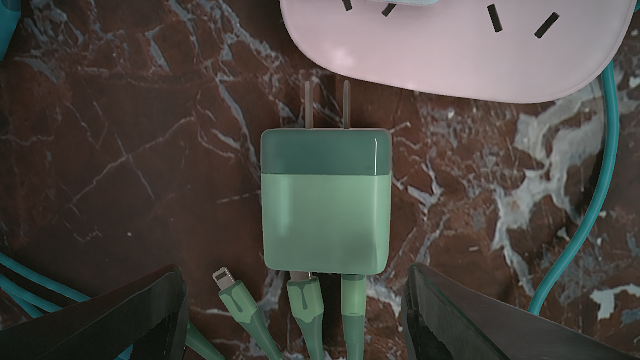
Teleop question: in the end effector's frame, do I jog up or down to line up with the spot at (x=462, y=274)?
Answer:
down
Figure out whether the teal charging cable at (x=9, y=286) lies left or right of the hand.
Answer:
left
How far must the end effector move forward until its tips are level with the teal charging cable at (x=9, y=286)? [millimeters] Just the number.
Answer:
66
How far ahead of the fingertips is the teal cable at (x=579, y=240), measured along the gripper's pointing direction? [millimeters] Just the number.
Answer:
30
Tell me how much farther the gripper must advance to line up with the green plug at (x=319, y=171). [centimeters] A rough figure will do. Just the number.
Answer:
3
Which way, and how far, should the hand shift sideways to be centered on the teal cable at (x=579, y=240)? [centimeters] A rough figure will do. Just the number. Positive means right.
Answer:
9
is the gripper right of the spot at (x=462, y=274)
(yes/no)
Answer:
no
